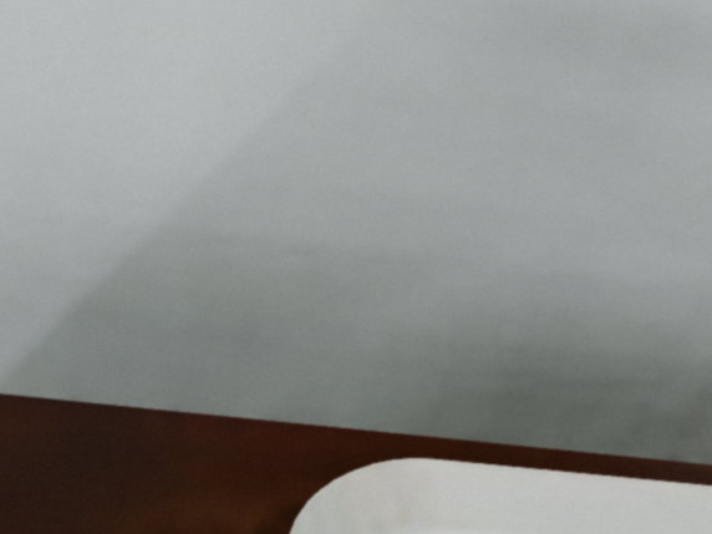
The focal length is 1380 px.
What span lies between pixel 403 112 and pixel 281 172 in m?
0.03

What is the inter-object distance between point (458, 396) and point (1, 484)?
0.21 metres

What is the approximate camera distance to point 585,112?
1.086ft

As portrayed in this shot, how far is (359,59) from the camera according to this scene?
12.49 inches

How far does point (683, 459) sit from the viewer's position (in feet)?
1.38

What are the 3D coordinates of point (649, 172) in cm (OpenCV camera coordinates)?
(7.3, -2.4, 34.5)

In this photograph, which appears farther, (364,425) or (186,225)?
(364,425)

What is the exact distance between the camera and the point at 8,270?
1.163ft

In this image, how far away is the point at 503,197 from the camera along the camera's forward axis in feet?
1.14

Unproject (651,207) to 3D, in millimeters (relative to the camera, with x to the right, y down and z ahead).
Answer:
(75, -15, 352)

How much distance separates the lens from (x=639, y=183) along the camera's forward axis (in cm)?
34.7

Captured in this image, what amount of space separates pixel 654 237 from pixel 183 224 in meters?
0.12

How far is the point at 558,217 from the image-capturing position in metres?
0.35

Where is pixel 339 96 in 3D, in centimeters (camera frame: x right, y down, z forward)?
(-0.4, -4.0, 32.4)

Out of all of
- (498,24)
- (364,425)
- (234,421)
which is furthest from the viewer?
(364,425)

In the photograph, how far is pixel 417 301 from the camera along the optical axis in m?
0.37

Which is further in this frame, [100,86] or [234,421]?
[100,86]

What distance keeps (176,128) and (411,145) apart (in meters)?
0.06

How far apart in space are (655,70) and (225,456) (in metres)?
0.16

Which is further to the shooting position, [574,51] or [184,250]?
[184,250]

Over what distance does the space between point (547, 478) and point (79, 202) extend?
0.19 metres

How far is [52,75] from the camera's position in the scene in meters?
0.32

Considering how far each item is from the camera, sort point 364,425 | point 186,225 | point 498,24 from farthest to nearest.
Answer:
1. point 364,425
2. point 186,225
3. point 498,24
